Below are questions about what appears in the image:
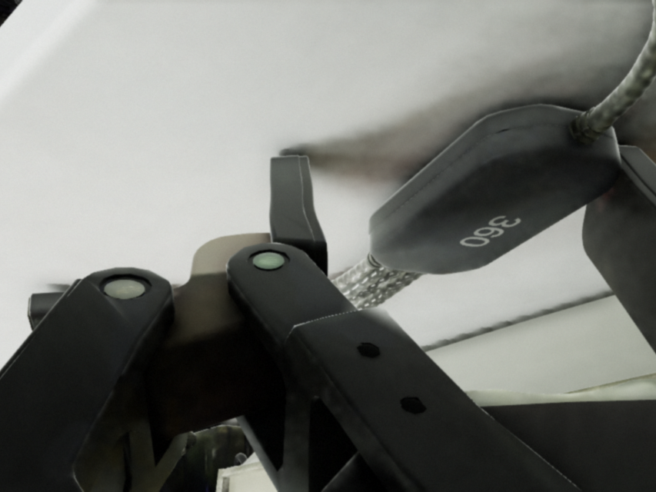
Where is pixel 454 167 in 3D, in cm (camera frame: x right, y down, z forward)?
(2.2, -1.4, 15.1)

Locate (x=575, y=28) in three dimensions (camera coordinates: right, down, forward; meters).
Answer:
(0.036, -0.032, 0.126)

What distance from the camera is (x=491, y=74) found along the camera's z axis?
136mm

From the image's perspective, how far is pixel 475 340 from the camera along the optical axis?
264 millimetres

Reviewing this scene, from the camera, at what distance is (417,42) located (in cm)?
12.7

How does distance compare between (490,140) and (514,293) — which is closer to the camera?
(490,140)

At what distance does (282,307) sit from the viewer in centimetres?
10.7

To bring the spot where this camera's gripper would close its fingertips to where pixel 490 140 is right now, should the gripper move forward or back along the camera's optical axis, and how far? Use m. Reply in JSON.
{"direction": "back", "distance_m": 0.025}

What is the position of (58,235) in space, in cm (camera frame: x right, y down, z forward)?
(-5.8, -0.2, 18.5)

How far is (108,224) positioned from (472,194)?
7.8 cm

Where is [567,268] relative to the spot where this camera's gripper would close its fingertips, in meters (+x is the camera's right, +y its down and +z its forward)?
(0.038, 0.015, 0.054)

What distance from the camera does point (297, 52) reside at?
127mm

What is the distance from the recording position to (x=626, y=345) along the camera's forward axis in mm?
201

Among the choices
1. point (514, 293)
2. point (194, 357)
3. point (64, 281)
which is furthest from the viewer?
point (514, 293)

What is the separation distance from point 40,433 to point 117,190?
0.087m

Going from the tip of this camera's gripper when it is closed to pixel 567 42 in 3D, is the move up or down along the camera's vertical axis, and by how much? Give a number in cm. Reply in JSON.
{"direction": "up", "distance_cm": 2.1}

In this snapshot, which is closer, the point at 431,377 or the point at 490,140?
the point at 431,377

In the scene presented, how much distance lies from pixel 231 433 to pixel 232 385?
0.923 ft

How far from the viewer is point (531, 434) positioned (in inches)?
3.54

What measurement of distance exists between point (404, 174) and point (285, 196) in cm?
3.7

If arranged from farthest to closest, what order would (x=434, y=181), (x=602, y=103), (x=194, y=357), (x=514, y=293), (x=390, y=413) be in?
1. (x=514, y=293)
2. (x=434, y=181)
3. (x=602, y=103)
4. (x=194, y=357)
5. (x=390, y=413)

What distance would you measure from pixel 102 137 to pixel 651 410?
0.098 metres

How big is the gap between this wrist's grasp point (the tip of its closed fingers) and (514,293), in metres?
0.079

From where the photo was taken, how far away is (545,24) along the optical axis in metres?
0.124

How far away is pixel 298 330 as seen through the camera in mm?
95

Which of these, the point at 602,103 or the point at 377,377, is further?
the point at 602,103
